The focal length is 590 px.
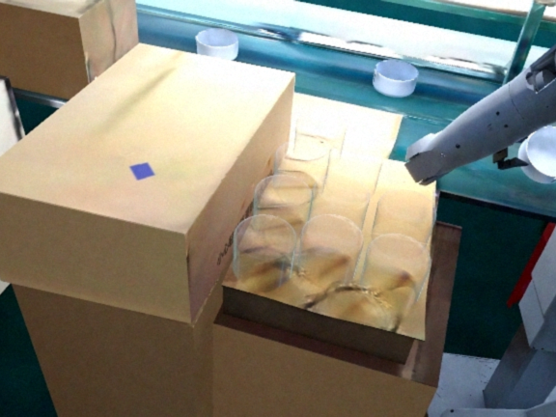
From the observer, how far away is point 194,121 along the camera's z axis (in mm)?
1554

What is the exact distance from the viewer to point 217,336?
1.621 m

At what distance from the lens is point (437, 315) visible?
1661 mm

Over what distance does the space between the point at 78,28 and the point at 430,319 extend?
1.413 m

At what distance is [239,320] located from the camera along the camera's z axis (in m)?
1.598

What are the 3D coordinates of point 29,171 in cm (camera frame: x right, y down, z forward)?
(-56.9, -8.5, 135.7)

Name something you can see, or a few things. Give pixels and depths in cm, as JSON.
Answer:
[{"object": "tan cardboard box", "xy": [107, 234], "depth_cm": 130.2}, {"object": "green pole", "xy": [512, 70], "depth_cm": 200.7}, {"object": "clear cup", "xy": [330, 234], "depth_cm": 150.4}]

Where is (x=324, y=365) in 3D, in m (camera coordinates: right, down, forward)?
(0.124, 0.415, 1.564)

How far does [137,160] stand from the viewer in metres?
1.414

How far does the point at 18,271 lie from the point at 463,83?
1835 mm

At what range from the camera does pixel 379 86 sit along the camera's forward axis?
2.303m

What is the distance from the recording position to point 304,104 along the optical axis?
221.0cm

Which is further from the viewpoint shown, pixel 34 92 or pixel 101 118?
pixel 34 92

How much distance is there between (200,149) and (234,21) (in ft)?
4.688

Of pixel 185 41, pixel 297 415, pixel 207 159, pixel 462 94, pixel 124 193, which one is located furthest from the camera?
pixel 185 41

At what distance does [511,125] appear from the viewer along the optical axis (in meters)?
1.181

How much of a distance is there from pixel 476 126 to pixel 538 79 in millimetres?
147

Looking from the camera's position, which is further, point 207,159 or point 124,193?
point 207,159
